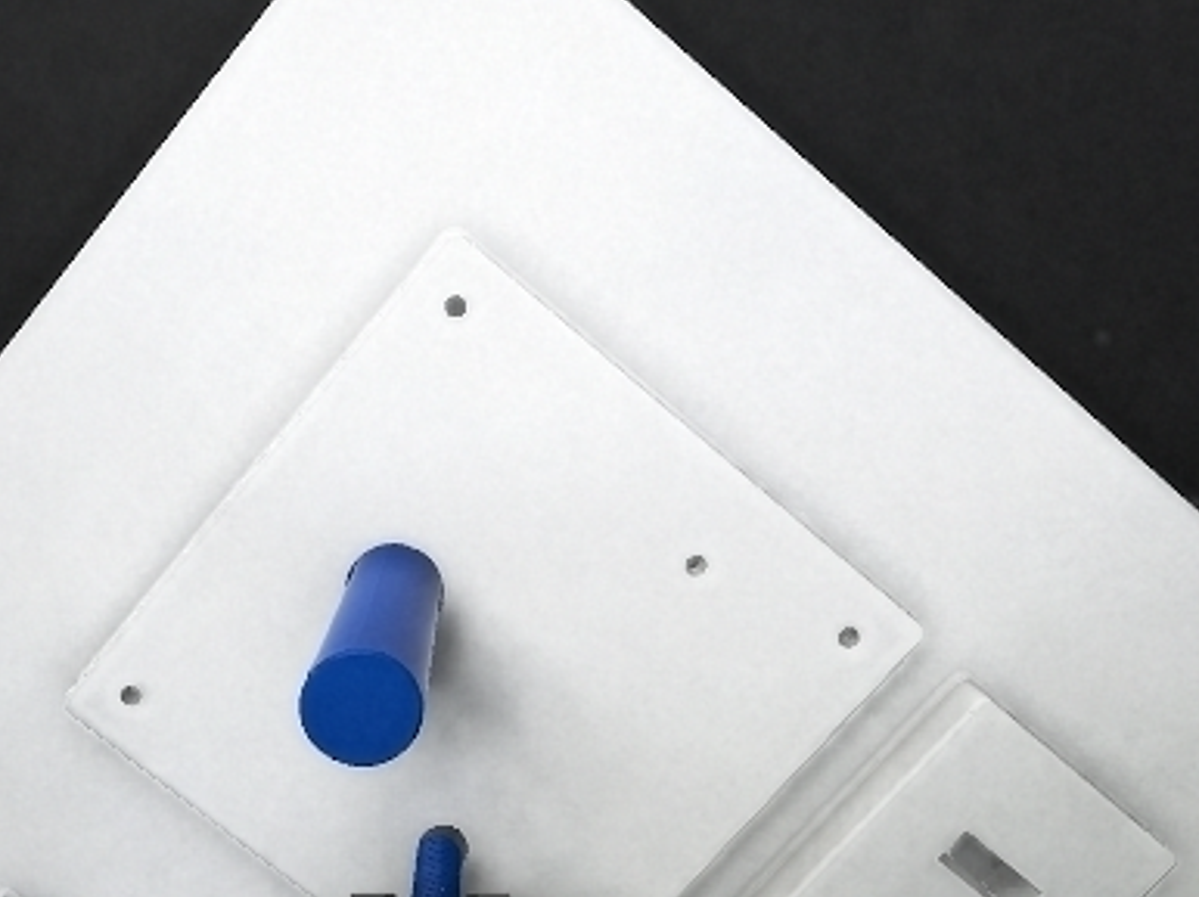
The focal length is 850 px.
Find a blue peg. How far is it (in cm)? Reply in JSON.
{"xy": [389, 613], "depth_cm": 12.1}
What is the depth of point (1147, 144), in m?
0.154
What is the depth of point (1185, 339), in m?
0.158
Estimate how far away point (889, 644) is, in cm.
15.1
